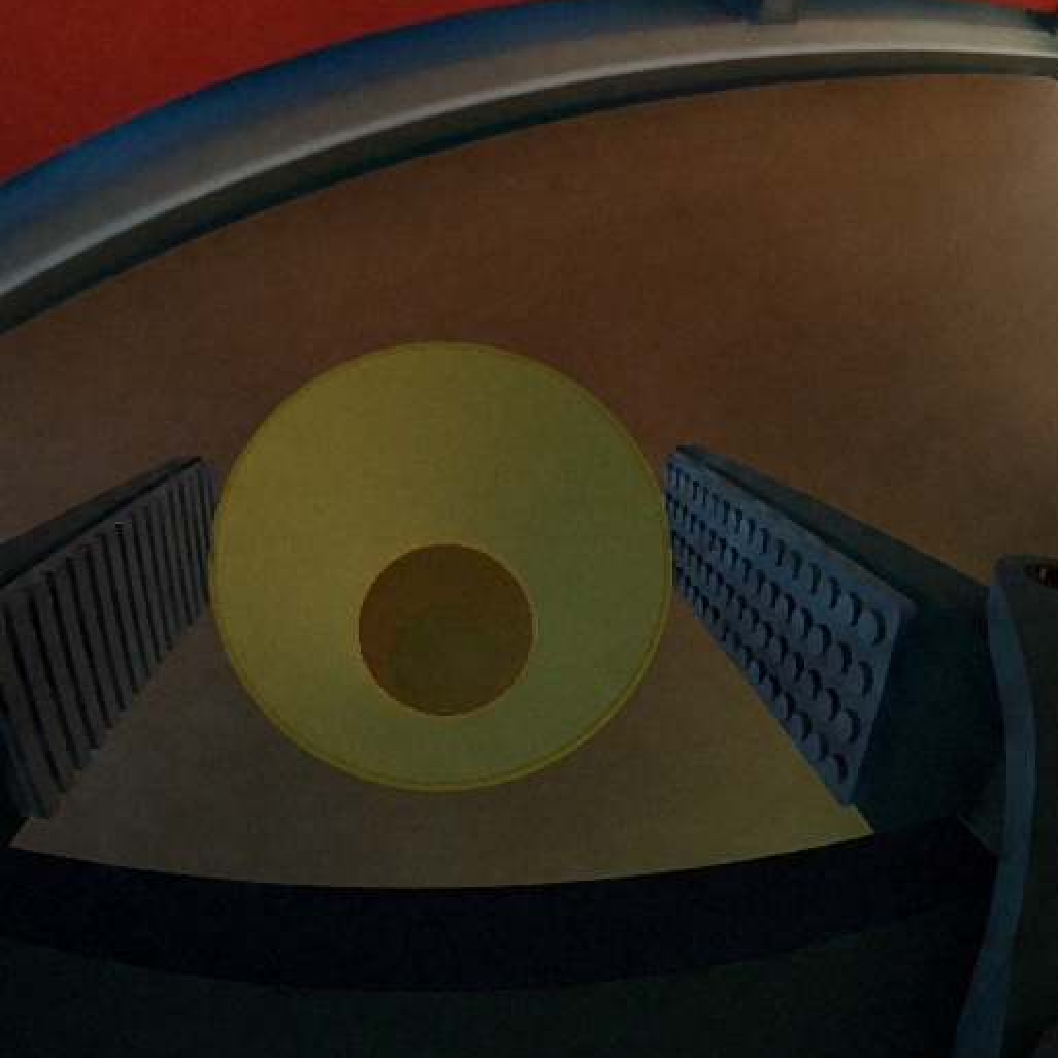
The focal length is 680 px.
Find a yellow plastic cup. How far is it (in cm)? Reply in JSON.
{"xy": [444, 570], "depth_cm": 19.1}
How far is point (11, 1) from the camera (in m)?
0.22
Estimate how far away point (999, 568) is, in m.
0.04
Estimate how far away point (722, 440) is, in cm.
34.7
